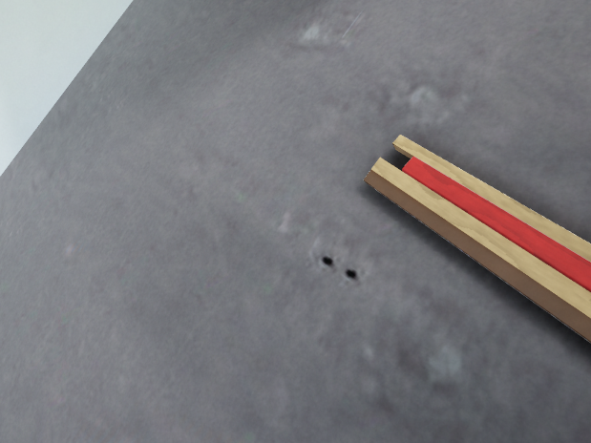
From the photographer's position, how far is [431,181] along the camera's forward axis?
0.486 feet

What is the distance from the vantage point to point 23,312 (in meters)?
0.248

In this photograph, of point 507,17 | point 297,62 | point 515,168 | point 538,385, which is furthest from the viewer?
point 297,62

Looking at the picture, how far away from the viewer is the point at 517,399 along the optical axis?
0.118 meters

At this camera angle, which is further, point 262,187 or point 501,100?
point 262,187

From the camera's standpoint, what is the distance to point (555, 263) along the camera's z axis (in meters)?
0.120

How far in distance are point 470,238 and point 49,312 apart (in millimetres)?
221

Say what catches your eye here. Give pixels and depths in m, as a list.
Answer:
- shuttle [550, 273]: 0.121 m

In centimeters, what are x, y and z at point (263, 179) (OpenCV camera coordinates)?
(-1.4, -1.9, 19.7)

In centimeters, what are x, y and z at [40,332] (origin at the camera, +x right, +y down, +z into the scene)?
(-14.0, 6.1, 23.3)

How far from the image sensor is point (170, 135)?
24.6 centimetres

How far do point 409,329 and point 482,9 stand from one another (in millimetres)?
132

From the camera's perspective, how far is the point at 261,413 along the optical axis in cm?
15.3

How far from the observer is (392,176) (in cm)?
15.8

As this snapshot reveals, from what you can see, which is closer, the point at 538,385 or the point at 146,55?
the point at 538,385

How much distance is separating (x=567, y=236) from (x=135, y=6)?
336mm

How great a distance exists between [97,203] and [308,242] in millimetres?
149

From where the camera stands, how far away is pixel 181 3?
0.299m
